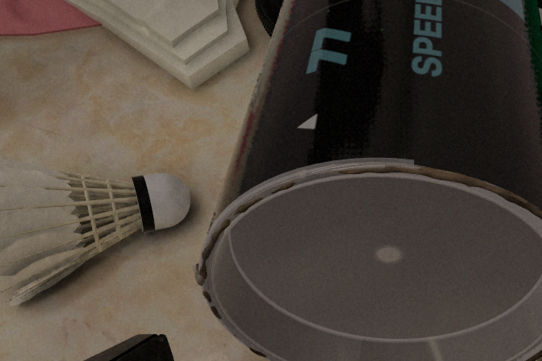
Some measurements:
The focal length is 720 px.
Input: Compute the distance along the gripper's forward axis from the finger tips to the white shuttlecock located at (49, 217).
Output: 12.2cm.
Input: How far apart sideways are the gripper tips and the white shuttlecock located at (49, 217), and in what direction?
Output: Left by 14.6cm.
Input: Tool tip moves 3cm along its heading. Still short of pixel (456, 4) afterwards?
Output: Yep.
